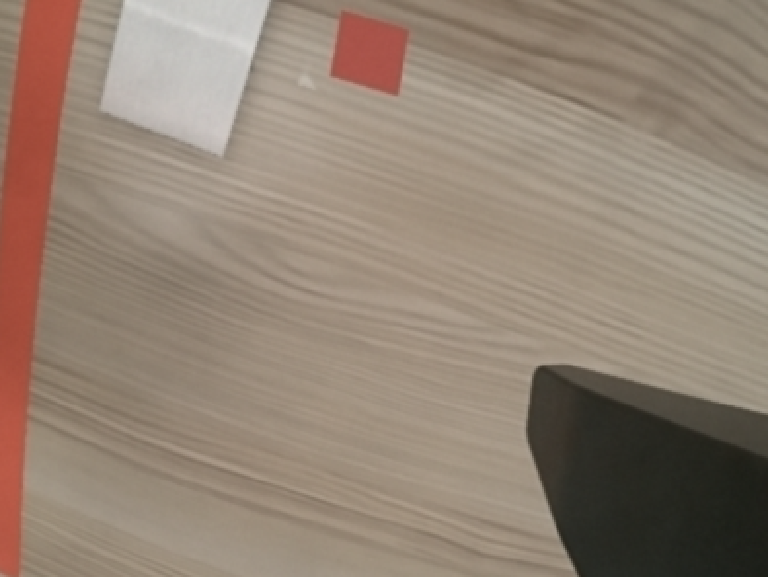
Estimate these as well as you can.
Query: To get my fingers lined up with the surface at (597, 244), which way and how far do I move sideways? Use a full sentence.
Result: Measured sideways from the fingers, the position of the surface at (597, 244) is 10.0 cm to the right.
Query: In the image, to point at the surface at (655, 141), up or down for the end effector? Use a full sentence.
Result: The gripper, to aim squarely at the surface at (655, 141), must move in the image up.
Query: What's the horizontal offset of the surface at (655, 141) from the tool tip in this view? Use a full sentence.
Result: Measured sideways from the fingers, the position of the surface at (655, 141) is 11.2 cm to the right.
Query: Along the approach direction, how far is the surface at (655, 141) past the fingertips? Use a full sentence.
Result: The gripper's remaining advance to be level with the surface at (655, 141) is 11.2 cm.
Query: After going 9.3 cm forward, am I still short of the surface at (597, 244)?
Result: yes
